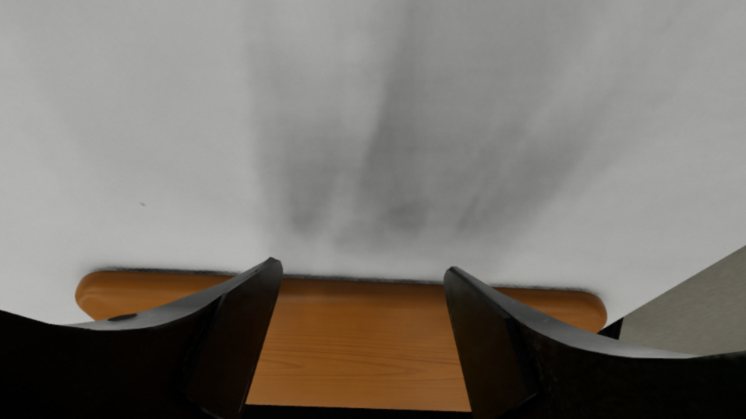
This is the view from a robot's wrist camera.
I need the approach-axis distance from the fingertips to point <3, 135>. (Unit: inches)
Close to 0.9 inches.

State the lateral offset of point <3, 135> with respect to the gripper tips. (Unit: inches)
Estimate: 6.2 inches left.

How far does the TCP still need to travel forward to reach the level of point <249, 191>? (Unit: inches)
Around 0.9 inches to go.

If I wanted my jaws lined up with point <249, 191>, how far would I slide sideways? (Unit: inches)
Looks like 2.3 inches left.

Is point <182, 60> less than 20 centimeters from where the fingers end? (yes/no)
Yes

